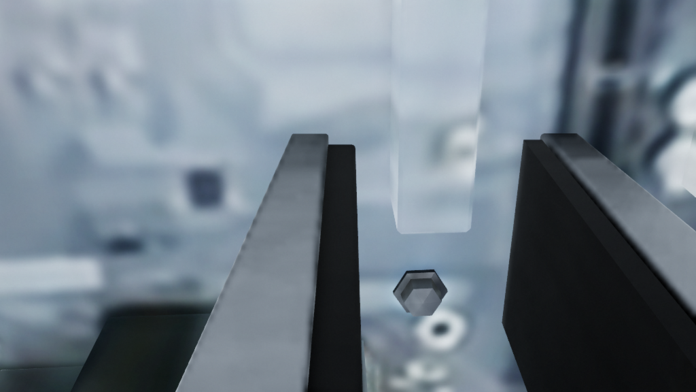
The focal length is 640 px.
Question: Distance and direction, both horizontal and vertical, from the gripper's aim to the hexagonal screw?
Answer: left 0.1 cm; down 1.2 cm

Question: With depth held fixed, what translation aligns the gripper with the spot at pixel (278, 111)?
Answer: left 1.8 cm; up 1.2 cm

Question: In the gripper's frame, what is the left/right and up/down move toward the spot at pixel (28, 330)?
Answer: left 5.5 cm; down 2.0 cm

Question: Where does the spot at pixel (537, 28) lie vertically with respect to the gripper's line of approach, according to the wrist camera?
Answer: up 2.2 cm

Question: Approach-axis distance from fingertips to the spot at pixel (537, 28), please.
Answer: 0.8 cm

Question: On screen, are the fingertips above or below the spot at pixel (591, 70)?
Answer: below

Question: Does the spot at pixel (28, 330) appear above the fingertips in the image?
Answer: no

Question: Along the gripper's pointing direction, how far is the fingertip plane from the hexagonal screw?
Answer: 0.6 cm

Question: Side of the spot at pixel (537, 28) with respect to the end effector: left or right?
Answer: right

